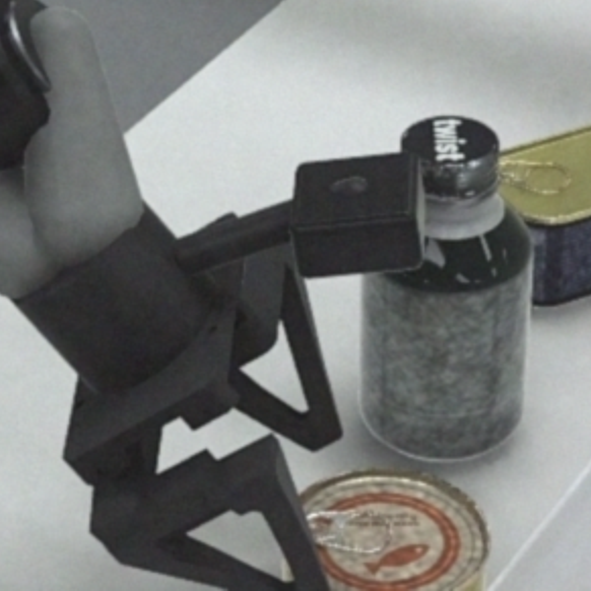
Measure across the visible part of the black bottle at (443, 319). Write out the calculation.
Real span ≈ 6.5 cm
Opposite edges: (359, 318), (529, 321)
Span in pixels = √((529 - 359)² + (321 - 318)²) = 170 px
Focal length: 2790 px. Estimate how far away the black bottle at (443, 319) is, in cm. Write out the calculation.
Depth = focal length × real span / span in pixels = 2790 × 6.5 / 170 = 106.7 cm
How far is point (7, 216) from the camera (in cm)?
92.7
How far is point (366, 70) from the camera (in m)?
1.333
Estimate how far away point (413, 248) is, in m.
0.904
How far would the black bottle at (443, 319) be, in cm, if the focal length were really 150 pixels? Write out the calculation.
Depth = focal length × real span / span in pixels = 150 × 6.5 / 170 = 5.7 cm
